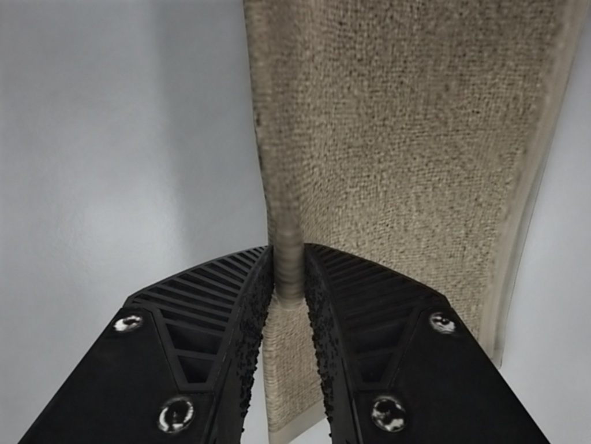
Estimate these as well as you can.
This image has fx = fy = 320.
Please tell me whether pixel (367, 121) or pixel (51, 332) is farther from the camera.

pixel (51, 332)

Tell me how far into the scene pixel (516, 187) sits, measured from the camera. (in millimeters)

175 millimetres

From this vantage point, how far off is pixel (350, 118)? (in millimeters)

138 millimetres

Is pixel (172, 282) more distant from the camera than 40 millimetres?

yep

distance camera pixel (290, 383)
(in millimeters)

164 millimetres

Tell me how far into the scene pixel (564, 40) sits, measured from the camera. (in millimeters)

145 millimetres

